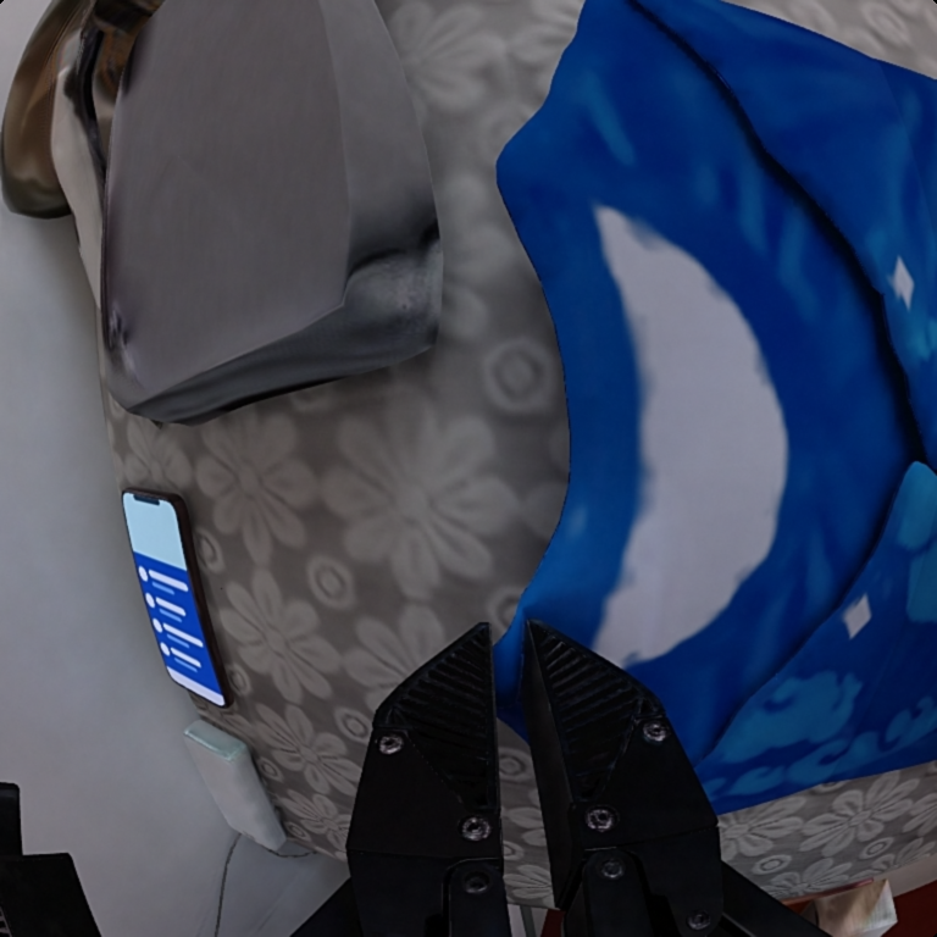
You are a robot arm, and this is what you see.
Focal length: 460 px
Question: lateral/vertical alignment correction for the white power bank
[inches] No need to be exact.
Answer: Left: 8 inches and down: 9 inches.

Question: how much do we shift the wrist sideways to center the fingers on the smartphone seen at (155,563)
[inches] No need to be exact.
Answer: Left: 9 inches.

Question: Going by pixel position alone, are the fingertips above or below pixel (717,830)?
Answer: Above.

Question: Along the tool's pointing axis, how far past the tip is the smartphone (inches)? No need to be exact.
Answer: Approximately 5 inches.

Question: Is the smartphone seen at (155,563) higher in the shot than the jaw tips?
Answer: Yes.

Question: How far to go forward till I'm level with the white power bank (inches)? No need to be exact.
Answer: Approximately 4 inches.

